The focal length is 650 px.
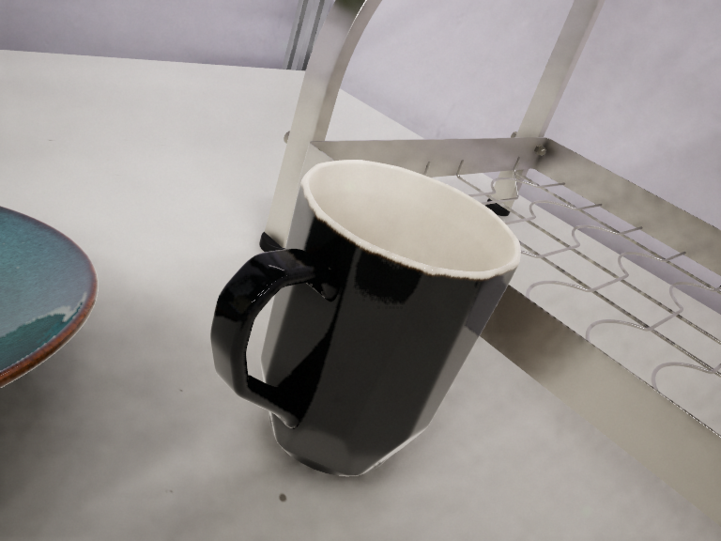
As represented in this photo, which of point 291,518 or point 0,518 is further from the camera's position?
point 291,518

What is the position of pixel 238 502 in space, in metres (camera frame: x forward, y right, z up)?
(0.244, -0.046, -0.087)

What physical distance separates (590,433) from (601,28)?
430mm

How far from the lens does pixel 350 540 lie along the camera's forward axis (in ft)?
0.80

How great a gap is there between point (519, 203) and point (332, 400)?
1.470 ft

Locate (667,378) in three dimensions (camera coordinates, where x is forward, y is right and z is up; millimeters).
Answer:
(425, 201, -71)

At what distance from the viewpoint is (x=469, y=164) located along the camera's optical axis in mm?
498

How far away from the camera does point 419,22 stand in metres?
0.76

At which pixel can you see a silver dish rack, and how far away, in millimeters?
(615, 416), 261 millimeters

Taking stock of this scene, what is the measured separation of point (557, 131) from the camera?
0.67 m

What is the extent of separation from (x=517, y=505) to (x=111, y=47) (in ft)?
2.08

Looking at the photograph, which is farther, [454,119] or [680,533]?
[454,119]

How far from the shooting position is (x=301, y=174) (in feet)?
1.22

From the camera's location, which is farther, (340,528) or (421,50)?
(421,50)

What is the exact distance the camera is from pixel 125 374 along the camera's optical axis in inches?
11.09

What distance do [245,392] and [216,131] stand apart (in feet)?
1.28

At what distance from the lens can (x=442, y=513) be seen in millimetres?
269

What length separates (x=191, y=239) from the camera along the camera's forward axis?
0.39 m
